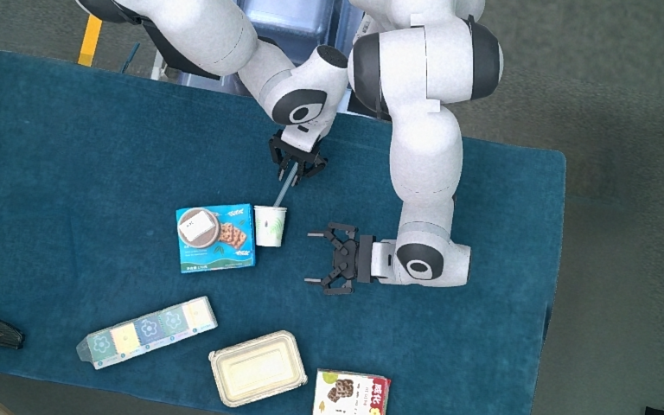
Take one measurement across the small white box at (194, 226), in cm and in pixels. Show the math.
Actual span ≈ 6.1 cm
Edges: (184, 234), (209, 217)
Span in pixels = √((209 − 184)² + (234 − 217)²) = 30 px
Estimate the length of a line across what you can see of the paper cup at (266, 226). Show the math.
Actual span ≈ 5.9 cm
Edges: (255, 226), (283, 228)
Span in pixels = √((283 − 255)² + (228 − 226)²) = 28 px
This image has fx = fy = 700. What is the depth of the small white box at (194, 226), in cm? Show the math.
Depth = focal length × actual span ÷ span in pixels = 700 × 6.1 ÷ 30 = 142.3 cm
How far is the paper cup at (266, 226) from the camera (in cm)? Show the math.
Depth = focal length × actual span ÷ span in pixels = 700 × 5.9 ÷ 28 = 147.5 cm
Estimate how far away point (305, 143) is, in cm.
134.0
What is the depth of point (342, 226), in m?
1.424
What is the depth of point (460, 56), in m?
0.952
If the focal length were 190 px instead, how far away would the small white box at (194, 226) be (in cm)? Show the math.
Depth = focal length × actual span ÷ span in pixels = 190 × 6.1 ÷ 30 = 38.6 cm
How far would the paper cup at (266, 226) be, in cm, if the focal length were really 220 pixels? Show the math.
Depth = focal length × actual span ÷ span in pixels = 220 × 5.9 ÷ 28 = 46.4 cm
